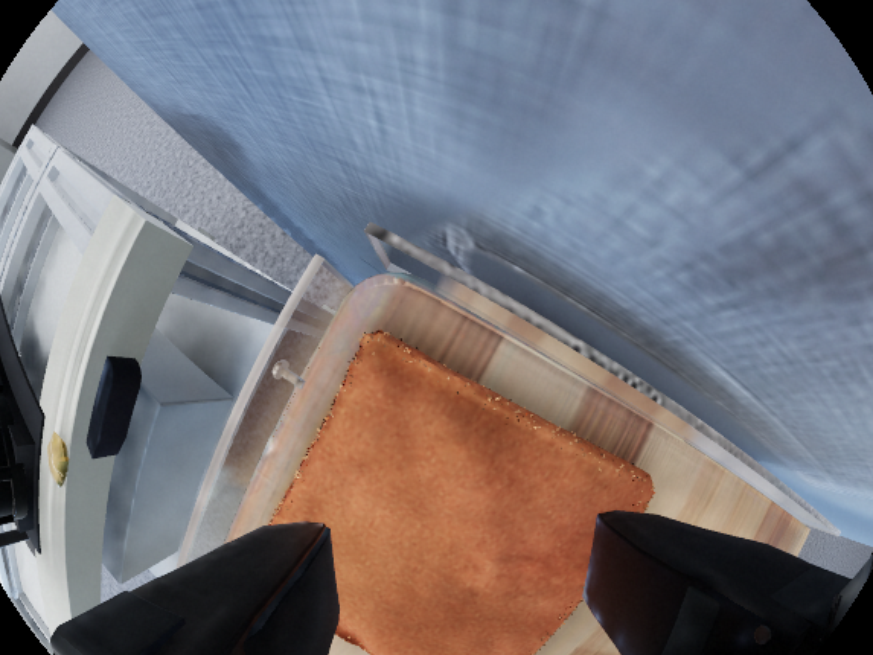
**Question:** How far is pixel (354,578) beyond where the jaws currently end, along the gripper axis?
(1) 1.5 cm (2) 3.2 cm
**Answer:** (2)

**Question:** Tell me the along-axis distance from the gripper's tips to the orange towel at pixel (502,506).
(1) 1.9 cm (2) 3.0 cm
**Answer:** (2)

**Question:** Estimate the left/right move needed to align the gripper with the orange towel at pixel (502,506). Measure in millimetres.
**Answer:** Right: 12 mm

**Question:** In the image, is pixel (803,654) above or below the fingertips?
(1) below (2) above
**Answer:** (1)

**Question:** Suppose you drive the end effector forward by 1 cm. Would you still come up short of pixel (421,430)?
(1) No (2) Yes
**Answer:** (2)

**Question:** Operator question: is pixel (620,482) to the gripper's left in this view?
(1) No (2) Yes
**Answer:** (1)

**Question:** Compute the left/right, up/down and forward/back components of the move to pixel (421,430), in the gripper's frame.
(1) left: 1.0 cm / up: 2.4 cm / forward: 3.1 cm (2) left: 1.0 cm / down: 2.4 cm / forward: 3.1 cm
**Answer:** (1)

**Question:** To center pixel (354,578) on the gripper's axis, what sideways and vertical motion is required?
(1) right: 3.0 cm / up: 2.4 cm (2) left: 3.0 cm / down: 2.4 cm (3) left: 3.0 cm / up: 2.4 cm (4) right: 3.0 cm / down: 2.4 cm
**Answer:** (2)

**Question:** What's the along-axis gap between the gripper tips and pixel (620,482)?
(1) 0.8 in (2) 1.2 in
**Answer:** (2)

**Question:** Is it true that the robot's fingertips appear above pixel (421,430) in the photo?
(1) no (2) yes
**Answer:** (1)

